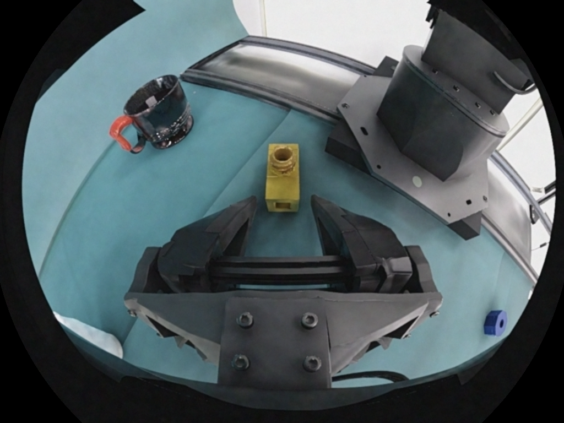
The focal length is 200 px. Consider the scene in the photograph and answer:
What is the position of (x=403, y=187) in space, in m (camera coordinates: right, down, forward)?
(0.100, -0.020, 0.144)

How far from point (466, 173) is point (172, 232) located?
0.298 m

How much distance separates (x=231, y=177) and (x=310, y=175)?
3.07 inches

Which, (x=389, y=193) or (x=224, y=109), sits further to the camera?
(x=224, y=109)

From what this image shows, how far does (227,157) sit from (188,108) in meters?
0.086

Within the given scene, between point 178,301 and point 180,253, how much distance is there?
2.4 centimetres

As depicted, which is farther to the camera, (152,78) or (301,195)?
(152,78)

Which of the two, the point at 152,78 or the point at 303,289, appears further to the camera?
the point at 152,78

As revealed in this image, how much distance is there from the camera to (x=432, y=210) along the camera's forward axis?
0.137 m

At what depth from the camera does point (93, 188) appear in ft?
0.648

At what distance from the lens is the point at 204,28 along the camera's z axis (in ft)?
0.790

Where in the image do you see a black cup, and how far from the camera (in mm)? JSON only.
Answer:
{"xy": [166, 119], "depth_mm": 173}

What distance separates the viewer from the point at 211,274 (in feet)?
0.281

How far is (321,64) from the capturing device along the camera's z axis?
0.282 metres

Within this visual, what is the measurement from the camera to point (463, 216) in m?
0.133

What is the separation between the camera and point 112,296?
5.77 inches

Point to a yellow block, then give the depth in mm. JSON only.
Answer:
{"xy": [278, 190], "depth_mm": 154}

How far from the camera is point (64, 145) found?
0.503ft

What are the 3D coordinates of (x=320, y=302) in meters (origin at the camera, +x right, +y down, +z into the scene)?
(0.011, 0.027, 0.054)
